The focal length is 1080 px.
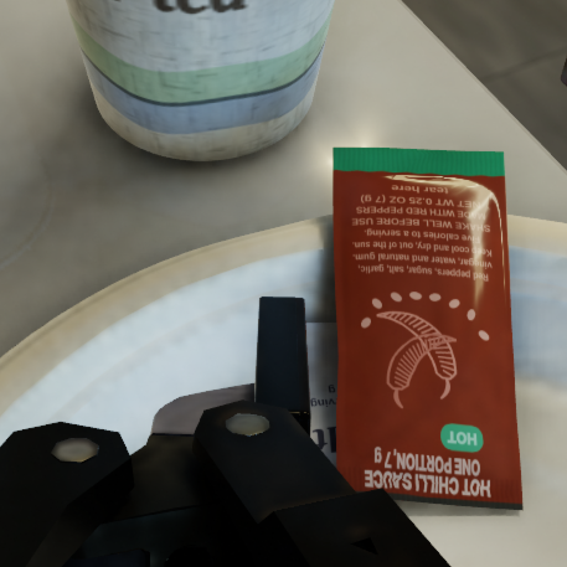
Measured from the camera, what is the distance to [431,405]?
0.699 feet

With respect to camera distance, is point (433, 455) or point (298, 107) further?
point (298, 107)

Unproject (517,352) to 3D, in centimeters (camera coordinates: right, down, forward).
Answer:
(5.0, 1.5, 23.2)

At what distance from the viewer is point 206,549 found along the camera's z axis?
117 millimetres

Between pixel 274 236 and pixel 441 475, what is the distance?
61 mm

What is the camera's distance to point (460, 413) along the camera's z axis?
0.700ft

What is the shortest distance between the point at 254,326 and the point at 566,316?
0.216 feet

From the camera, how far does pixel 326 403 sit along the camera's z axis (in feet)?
0.732

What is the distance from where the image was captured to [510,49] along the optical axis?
5.384ft

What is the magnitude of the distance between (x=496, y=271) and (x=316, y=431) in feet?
0.163

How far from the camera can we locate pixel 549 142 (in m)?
1.519

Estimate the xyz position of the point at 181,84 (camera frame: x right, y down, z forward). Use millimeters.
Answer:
(-23, -45, 248)

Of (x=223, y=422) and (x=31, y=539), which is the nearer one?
(x=31, y=539)

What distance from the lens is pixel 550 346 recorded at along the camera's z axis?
0.759 ft

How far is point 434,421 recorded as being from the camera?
21.2cm

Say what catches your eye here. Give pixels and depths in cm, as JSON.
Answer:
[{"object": "red chili sachet", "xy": [441, 273], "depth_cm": 22.2}]

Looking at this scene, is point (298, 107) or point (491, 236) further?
point (298, 107)
